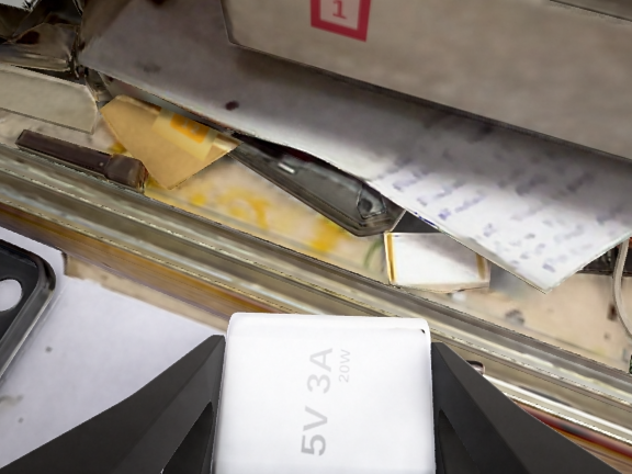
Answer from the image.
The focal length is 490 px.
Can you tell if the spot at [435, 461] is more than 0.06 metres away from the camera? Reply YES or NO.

YES

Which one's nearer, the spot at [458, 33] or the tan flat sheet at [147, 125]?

The spot at [458, 33]

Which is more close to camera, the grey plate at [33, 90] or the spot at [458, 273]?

The spot at [458, 273]

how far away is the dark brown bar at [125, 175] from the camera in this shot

0.181 metres

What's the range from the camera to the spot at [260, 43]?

0.158 metres

